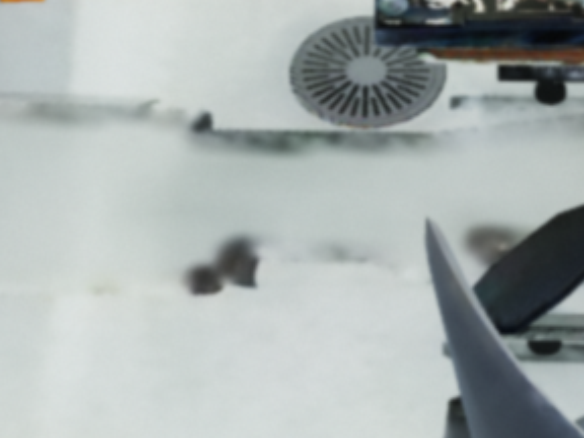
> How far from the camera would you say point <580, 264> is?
4.11 m
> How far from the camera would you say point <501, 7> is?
4.46 m
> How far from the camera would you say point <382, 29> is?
4.45 m
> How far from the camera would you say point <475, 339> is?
3.70 m
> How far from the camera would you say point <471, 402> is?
3.85 m
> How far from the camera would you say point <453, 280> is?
3.73 m
